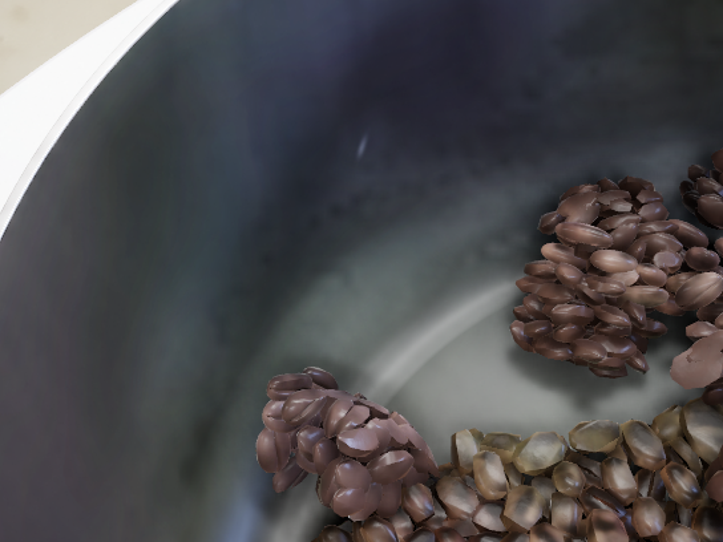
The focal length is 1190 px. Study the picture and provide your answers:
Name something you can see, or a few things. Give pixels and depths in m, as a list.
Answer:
- beans (635, 219): 0.260 m

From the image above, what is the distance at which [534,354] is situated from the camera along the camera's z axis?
26.8 cm

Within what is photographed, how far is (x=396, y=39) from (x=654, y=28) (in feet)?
0.200

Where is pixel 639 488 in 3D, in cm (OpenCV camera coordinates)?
(5.7, 4.4, 24.1)

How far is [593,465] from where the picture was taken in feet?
0.806

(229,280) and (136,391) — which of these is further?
(229,280)

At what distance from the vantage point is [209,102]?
21.1 cm

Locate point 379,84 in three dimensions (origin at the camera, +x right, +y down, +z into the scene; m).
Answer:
(0.004, -0.038, 0.245)

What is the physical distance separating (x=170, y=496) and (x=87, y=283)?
0.058 m

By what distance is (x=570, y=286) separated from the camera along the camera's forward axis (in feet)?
0.845

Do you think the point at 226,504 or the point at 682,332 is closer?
the point at 226,504

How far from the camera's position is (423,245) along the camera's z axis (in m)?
0.276

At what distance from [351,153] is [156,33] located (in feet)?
0.232

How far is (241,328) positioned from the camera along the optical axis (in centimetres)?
25.0

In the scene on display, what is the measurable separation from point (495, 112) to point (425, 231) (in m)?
0.032

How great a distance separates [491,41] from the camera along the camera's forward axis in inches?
9.93

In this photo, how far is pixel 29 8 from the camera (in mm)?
1456

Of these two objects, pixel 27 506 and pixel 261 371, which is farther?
pixel 261 371
